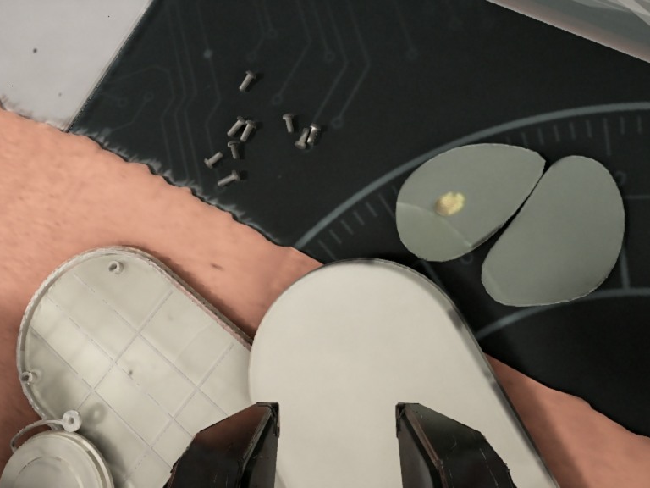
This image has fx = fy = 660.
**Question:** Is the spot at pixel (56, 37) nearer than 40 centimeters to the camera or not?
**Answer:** yes

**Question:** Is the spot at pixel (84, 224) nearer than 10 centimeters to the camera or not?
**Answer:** no

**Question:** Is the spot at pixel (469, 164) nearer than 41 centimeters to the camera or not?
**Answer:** yes

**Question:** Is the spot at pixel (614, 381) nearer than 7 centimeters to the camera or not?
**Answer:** no

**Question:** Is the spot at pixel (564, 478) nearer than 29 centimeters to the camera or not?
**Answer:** yes

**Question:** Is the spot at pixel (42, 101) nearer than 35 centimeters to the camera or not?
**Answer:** yes

